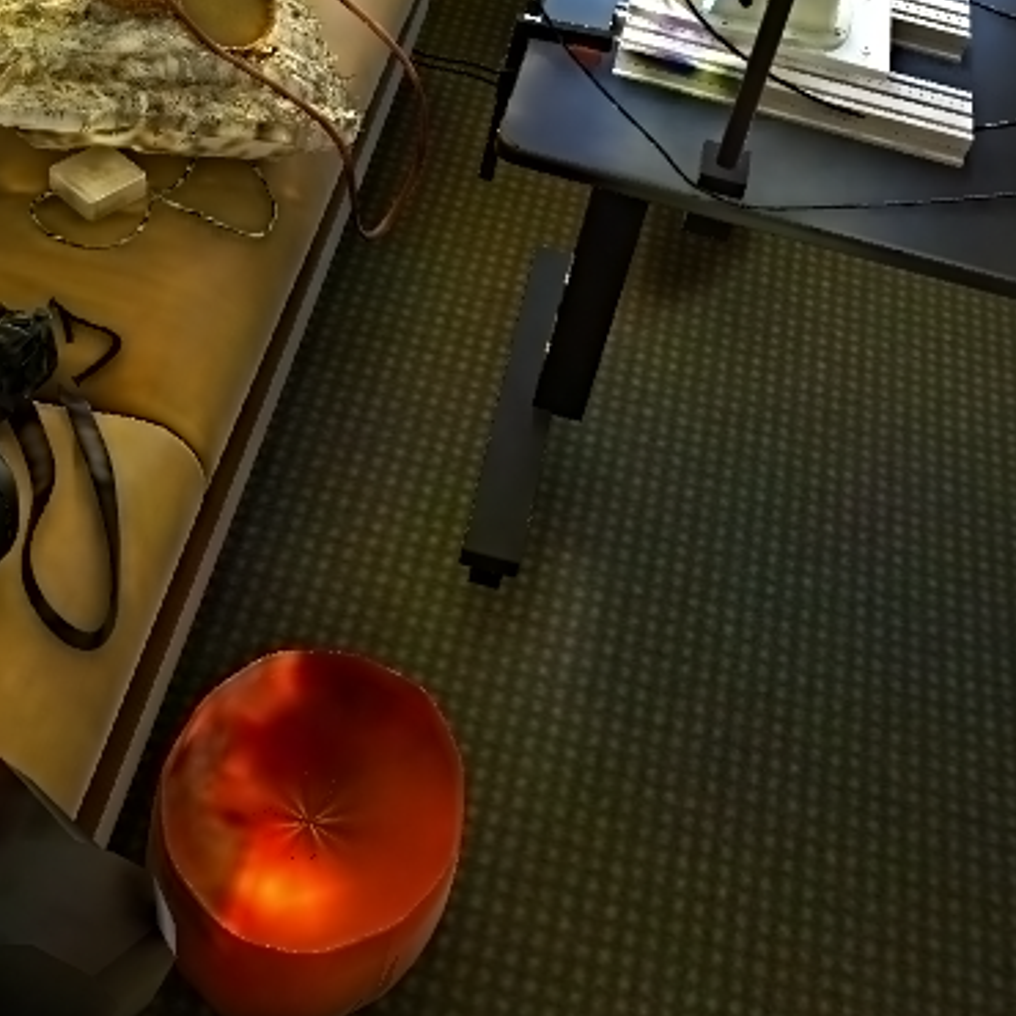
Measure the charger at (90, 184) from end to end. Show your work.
Real size ≈ 8.8 cm
Edge pixels: (63, 199), (133, 162)
Size in the image = √((133 - 63)² + (199 - 162)²) = 79 px
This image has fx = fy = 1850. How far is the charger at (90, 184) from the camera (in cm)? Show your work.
Distance from the camera = focal length × real size / size in the image = 1850 × 8.8 / 79 = 206.1 cm
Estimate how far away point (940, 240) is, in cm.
193.2
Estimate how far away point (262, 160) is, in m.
2.211
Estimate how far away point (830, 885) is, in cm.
216.6
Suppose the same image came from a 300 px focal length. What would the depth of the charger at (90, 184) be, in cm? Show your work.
Distance from the camera = focal length × real size / size in the image = 300 × 8.8 / 79 = 33.4 cm
